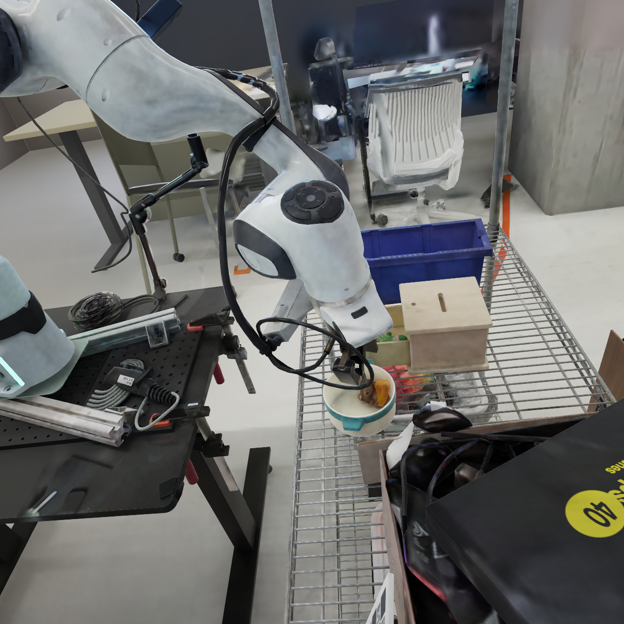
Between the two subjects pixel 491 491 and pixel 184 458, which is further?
pixel 184 458

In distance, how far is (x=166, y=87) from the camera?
0.53m

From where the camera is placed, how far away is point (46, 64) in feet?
1.75

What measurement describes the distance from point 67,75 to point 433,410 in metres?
0.56

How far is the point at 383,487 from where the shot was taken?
54.4 cm

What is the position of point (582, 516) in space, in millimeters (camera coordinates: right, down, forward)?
(218, 164, 372)

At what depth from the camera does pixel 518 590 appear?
1.079 feet

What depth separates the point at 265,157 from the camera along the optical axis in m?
0.64

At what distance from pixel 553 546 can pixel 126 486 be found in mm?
632

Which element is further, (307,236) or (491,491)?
(307,236)

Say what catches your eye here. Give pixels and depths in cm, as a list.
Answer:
- black electrical equipment (143, 384): 87.0 cm
- black cables (531, 440): 50.7 cm
- checkered calibration board (382, 607): 40.7 cm

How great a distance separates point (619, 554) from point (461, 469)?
0.550 feet

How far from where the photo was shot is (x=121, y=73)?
0.51m

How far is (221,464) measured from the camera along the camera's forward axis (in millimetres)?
897

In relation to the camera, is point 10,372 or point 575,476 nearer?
point 575,476

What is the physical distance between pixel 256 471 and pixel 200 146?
1.03 meters

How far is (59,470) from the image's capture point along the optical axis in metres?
0.80

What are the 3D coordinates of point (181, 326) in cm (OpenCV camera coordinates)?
(-29.7, 3.2, 105.6)
